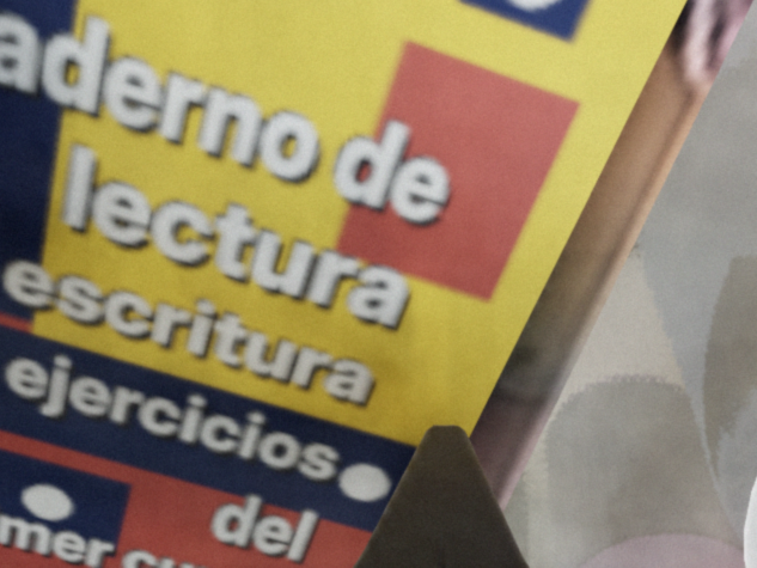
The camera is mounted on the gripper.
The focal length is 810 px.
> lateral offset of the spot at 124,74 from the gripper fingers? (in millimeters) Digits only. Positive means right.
-38
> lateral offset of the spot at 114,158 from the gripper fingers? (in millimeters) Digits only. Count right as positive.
-41
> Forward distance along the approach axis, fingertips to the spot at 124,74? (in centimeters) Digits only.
1.1
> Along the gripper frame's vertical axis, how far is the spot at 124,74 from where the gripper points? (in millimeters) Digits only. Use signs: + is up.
50
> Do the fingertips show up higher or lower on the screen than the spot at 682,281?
lower
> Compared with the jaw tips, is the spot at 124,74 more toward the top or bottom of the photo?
top
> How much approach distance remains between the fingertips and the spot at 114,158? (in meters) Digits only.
0.011
